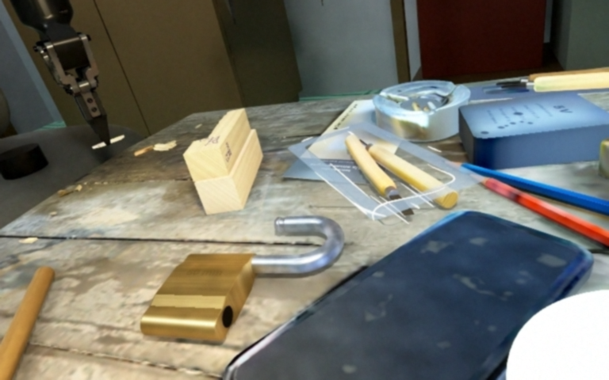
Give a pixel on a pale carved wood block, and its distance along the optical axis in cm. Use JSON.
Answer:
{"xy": [232, 132], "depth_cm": 34.4}

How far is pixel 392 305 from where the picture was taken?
0.629ft

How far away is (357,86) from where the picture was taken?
1.630 m

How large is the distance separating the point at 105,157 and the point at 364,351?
1.884ft

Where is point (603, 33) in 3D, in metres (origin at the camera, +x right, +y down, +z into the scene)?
(0.687, -0.360, 0.923)

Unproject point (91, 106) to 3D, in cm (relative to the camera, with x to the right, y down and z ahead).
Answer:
(-22.8, -9.0, 43.0)

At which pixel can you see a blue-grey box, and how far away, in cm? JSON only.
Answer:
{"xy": [517, 132], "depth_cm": 28.4}

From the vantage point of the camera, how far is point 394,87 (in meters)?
0.422

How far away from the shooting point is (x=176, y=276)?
0.774ft

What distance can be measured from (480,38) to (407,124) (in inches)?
35.31

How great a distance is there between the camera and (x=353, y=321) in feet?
0.617

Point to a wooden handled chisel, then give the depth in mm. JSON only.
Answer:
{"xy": [25, 309], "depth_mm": 251}

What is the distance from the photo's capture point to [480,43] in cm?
109.7

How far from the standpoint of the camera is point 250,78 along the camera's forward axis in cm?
132.2

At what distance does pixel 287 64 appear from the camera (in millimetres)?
1553

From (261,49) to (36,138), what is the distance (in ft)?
2.704

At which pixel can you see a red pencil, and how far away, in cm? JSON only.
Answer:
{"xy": [597, 237], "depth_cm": 21.0}

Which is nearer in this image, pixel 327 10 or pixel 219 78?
pixel 219 78

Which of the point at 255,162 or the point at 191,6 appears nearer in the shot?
the point at 255,162

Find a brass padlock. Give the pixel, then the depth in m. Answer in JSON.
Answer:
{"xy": [202, 314], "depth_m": 0.206}

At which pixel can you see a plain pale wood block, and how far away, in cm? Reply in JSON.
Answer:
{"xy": [219, 200], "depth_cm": 32.6}

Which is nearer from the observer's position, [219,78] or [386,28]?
[219,78]

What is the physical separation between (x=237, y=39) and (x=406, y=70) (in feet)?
1.749
